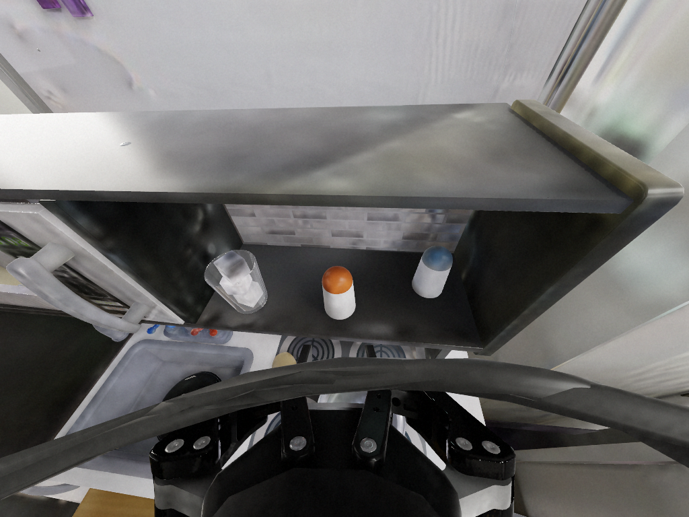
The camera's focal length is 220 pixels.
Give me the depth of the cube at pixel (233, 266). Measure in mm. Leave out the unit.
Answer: 206
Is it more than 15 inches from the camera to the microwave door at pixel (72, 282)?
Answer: No.
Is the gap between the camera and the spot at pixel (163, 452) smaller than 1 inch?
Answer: No.
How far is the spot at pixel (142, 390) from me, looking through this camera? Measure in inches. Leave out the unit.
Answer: 17.7
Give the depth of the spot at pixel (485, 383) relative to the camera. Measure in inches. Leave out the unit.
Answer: 1.3
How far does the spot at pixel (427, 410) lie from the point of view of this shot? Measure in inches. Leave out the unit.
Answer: 5.1
